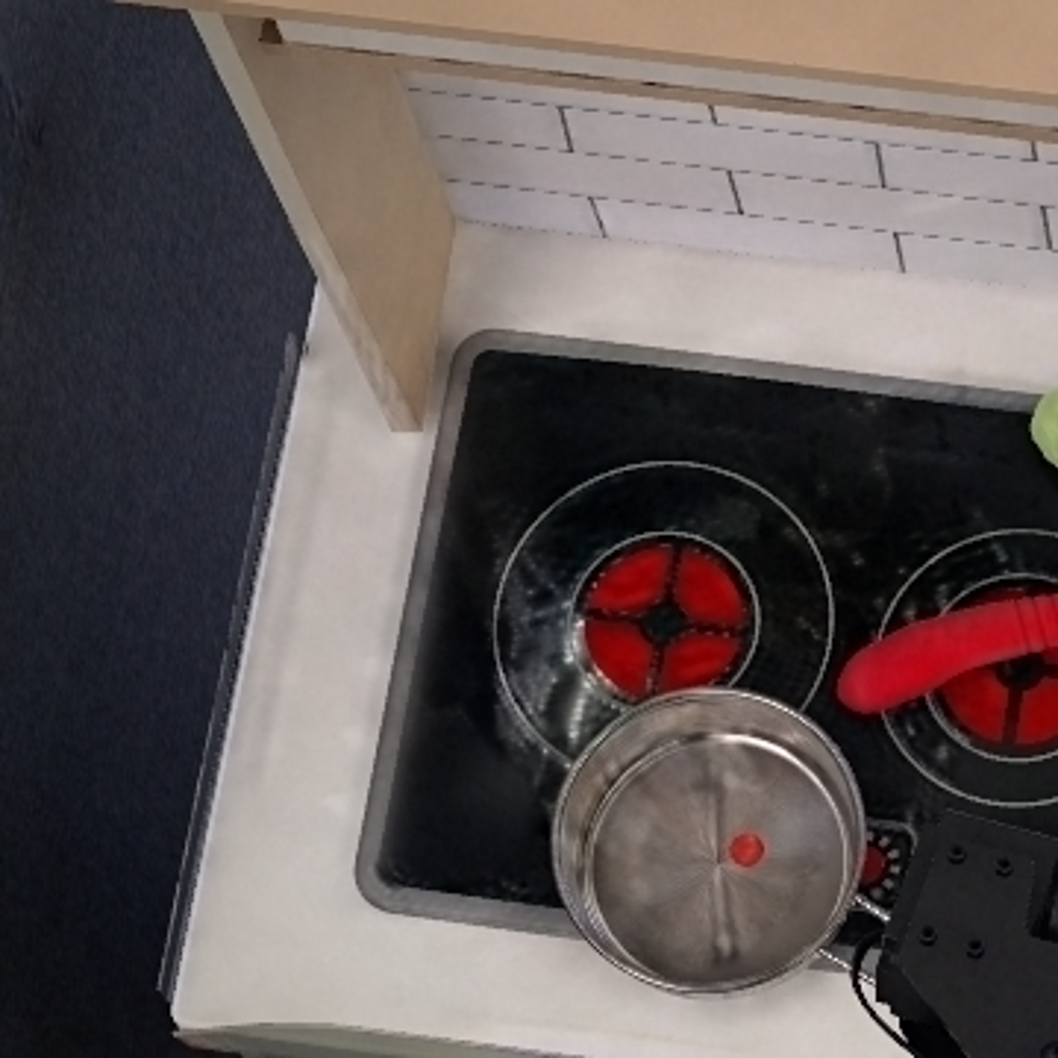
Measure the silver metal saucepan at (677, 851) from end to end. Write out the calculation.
Real size ≈ 9.8 cm
Opposite edges: (556, 882), (863, 805)
Apparent size = √((863 − 556)² + (882 − 805)²) = 317 px
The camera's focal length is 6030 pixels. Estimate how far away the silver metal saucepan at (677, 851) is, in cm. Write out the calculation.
Distance = focal length × real size / apparent size = 6030 × 9.8 / 317 = 186.4 cm
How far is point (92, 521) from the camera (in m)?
2.211
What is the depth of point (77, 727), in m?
2.218
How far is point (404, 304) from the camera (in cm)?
189.8
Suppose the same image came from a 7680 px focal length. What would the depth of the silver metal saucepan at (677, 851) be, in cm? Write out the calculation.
Distance = focal length × real size / apparent size = 7680 × 9.8 / 317 = 237.4 cm
